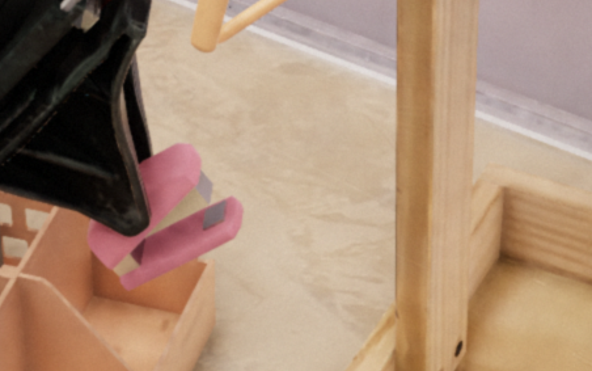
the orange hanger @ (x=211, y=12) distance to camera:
0.67 m.
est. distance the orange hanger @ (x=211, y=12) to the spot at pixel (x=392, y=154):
0.54 m.
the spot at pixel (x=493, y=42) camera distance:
1.24 m.
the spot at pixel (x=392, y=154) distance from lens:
1.20 m.
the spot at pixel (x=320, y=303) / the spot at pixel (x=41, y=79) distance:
0.29 m.
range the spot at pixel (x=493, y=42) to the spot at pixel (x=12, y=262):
0.30 m.
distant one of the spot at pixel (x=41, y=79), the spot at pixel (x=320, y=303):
The spot at pixel (x=320, y=303).
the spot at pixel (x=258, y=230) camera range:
1.15 m.
